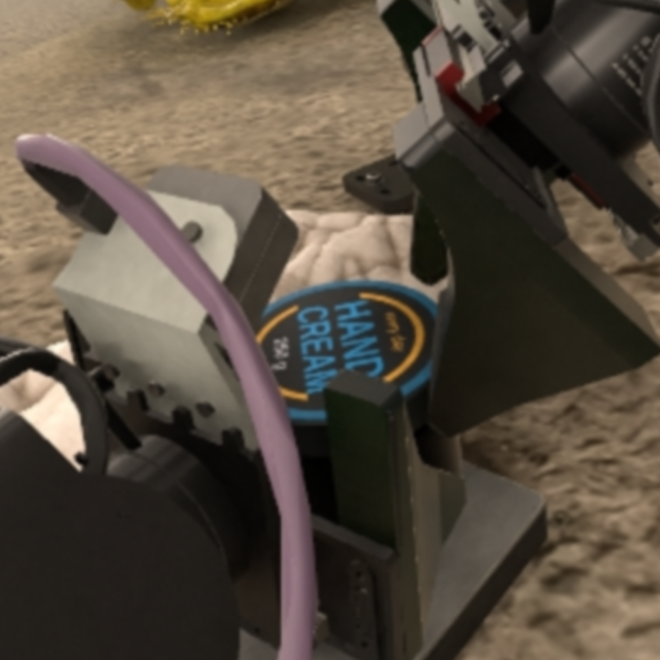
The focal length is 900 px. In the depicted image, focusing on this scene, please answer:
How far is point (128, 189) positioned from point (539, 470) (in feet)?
0.946

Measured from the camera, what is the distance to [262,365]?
159 millimetres

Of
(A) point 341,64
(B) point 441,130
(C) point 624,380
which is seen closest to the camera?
(B) point 441,130

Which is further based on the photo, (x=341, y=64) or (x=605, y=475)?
(x=341, y=64)

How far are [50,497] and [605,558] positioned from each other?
0.877ft

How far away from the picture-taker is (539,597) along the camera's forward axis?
14.13 inches

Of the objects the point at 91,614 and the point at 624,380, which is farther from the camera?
the point at 624,380

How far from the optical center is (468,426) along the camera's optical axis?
31.3 cm

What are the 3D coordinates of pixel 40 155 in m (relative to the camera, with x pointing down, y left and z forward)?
(-0.040, 0.066, 0.202)

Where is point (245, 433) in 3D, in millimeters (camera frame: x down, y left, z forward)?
(29, 24, 254)

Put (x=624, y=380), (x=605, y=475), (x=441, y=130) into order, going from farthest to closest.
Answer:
(x=624, y=380) > (x=605, y=475) > (x=441, y=130)

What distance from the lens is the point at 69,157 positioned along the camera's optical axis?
0.190 meters

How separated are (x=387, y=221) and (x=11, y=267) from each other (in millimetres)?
298

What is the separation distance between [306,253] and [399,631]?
32.7 centimetres

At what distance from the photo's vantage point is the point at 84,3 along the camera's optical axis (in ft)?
4.819

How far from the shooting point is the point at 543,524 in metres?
0.375

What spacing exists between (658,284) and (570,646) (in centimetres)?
25.3

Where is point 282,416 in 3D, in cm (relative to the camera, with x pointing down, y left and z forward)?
(1.5, 0.8, 15.7)

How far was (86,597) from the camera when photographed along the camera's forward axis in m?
0.163

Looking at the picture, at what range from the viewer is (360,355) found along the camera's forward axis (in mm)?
331

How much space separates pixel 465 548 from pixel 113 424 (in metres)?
0.161

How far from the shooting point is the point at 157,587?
0.560 feet
